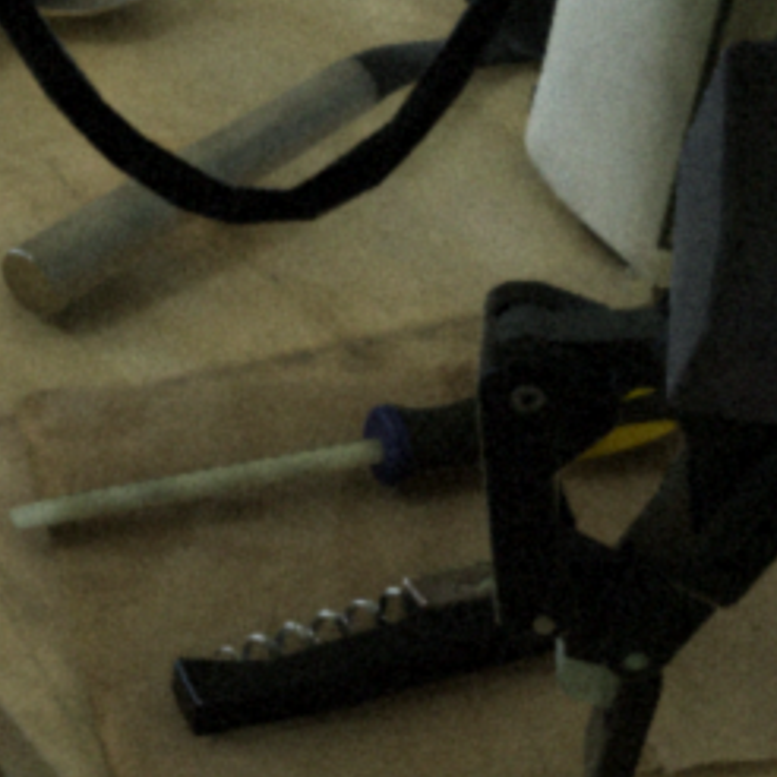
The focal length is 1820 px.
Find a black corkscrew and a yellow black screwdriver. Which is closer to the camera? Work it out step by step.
Black corkscrew: pixel (412, 652), depth: about 43.7 cm
Yellow black screwdriver: pixel (383, 446), depth: about 49.3 cm
Compare the depths: 43.7 < 49.3
Closer to the camera: black corkscrew
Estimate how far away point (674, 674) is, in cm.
46.5
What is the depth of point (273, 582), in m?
0.463
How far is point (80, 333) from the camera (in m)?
0.530
